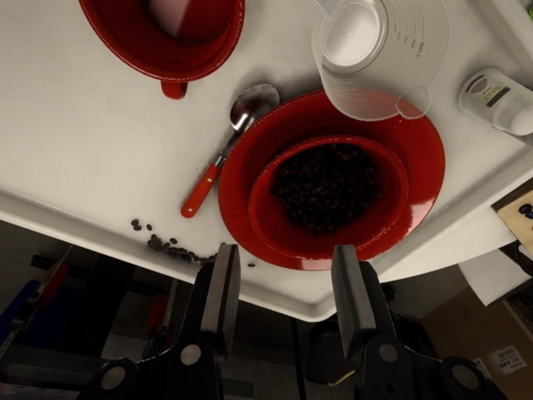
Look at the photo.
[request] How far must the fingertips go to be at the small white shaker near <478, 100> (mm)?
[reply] 260
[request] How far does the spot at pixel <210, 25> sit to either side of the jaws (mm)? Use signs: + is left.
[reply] +60
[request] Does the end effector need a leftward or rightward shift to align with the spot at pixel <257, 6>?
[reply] left
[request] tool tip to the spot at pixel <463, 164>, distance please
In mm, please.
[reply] 321
